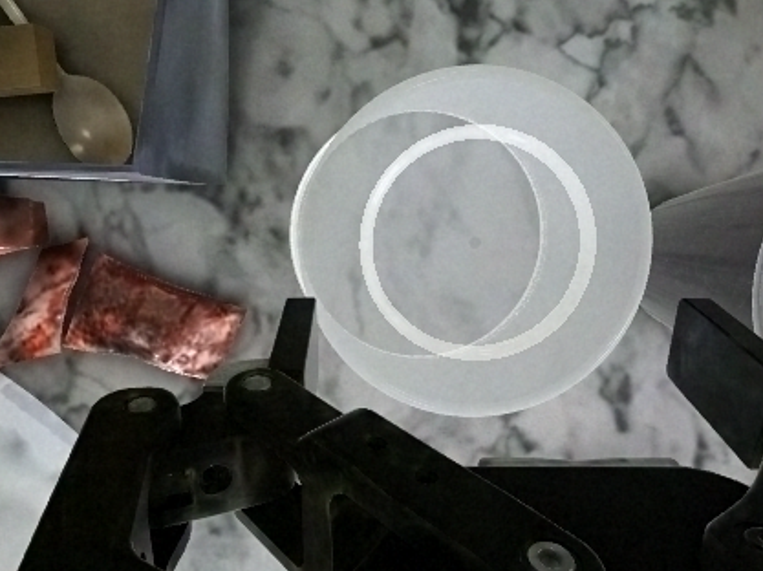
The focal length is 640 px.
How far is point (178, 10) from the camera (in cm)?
18.5
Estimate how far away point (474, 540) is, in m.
0.072
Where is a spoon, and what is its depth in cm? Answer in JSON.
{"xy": [99, 118], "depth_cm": 28.3}
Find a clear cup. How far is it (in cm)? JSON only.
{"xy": [540, 260], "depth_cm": 15.8}
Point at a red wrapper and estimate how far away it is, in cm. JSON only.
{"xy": [176, 330], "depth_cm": 28.2}
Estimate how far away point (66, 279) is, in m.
0.283
